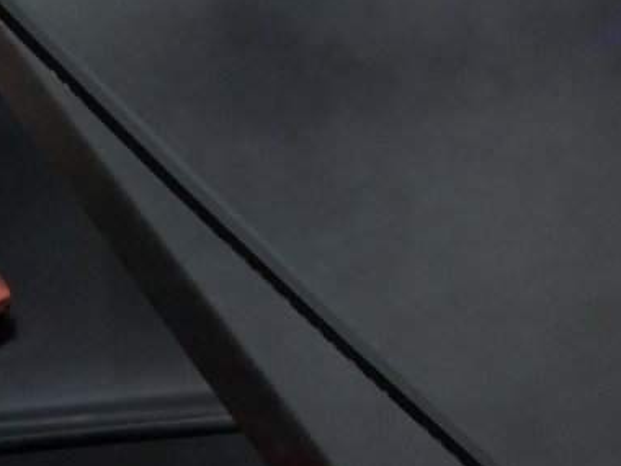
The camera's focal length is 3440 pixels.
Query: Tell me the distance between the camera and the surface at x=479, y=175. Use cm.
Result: 68 centimetres
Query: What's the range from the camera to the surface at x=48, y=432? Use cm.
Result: 131 centimetres
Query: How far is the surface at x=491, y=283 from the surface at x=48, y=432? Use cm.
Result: 70 centimetres
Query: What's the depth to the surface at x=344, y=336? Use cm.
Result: 41 centimetres
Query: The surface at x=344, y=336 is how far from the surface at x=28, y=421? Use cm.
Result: 91 centimetres
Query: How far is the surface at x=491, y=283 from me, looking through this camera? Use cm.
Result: 62 centimetres
